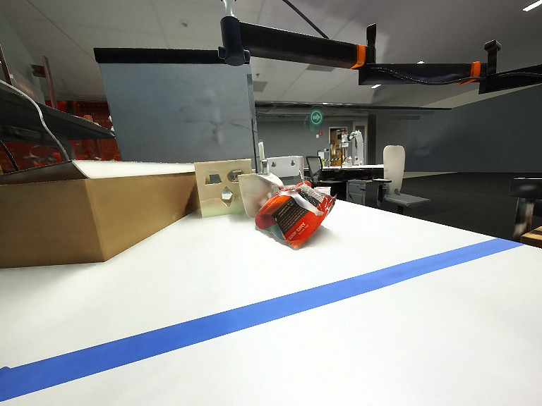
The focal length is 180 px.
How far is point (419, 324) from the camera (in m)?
0.131
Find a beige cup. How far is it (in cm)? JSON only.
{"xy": [253, 201], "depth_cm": 42.2}
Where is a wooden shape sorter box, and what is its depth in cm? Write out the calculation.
Position in the image: (210, 202)
Endpoints: (222, 160), (227, 214)
Span in pixels = √((227 − 222)² + (214 − 160)²) = 54 px
True span ≈ 14.2 cm
Distance from the camera = focal length × true span / span in pixels = 180 × 14.2 / 54 = 47.3 cm
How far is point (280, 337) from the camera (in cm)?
12.9
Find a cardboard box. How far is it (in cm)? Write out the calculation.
Position in the image: (112, 218)
Endpoints: (95, 160), (101, 262)
Span in pixels = √((101 − 95)² + (262 − 160)²) = 102 px
True span ≈ 14.8 cm
Distance from the camera = focal length × true span / span in pixels = 180 × 14.8 / 102 = 26.1 cm
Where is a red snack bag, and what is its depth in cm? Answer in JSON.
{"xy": [296, 210], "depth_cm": 30.1}
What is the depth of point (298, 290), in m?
0.176
